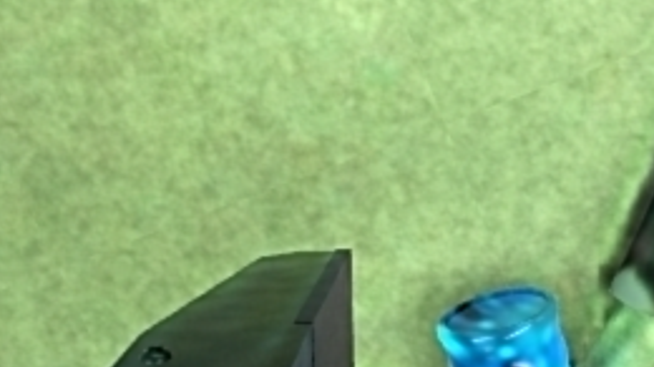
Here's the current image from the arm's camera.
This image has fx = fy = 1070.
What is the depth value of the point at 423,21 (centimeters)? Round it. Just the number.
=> 19
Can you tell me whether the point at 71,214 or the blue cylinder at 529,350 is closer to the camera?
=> blue cylinder at 529,350
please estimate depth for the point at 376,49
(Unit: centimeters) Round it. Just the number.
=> 19
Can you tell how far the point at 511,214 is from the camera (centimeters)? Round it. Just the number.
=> 20
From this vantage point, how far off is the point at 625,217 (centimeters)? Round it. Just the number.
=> 20
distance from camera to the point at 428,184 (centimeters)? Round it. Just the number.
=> 20
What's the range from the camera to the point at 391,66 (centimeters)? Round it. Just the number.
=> 20
